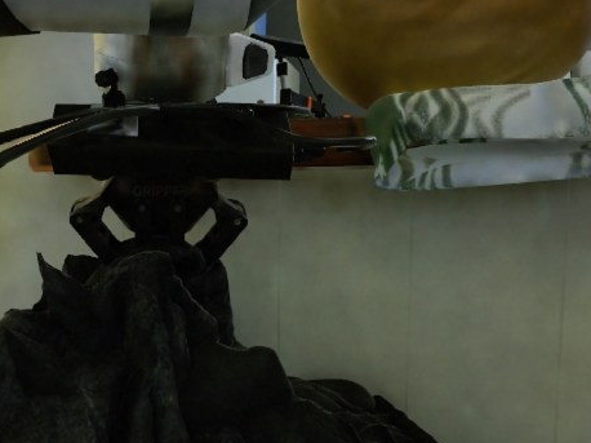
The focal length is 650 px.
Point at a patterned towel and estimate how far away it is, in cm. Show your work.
Pixel: (461, 140)
Endpoints: (507, 85), (515, 183)
Size in pixels = √((515 - 507)² + (183 - 85)²) = 98 px
Actual size ≈ 7.1 cm
Distance = focal length · actual size / size in pixels = 650 · 7.1 / 98 = 47.1 cm
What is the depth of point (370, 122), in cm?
51.2
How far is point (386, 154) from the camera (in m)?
0.489
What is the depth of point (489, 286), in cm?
57.0
